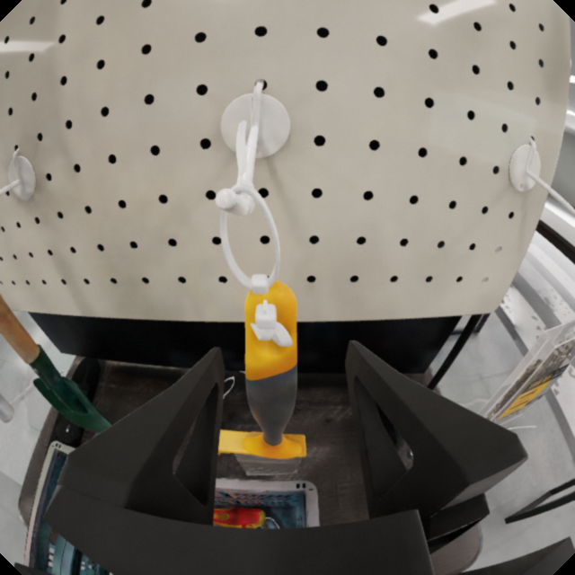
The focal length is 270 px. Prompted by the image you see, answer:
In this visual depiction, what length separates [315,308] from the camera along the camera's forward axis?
0.628 ft

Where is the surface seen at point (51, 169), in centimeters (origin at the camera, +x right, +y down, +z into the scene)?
(-15.3, -7.7, 11.5)

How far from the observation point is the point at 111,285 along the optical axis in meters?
0.175

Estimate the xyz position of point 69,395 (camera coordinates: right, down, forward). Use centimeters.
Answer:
(-17.5, 8.7, 15.4)

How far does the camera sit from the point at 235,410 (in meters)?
0.404

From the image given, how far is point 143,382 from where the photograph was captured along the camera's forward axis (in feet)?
1.417

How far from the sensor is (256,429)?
378 millimetres

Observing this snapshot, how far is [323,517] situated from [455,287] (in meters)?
0.331

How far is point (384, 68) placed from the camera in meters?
0.095

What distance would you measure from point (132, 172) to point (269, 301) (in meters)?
0.119

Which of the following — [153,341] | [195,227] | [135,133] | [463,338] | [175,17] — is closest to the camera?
[175,17]

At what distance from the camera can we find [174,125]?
0.112m

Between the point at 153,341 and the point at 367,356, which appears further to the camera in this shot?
the point at 153,341

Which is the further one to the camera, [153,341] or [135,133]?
[153,341]

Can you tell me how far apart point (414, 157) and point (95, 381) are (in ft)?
1.945

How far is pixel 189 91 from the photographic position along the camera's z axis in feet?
0.334

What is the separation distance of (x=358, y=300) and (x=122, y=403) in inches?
17.68
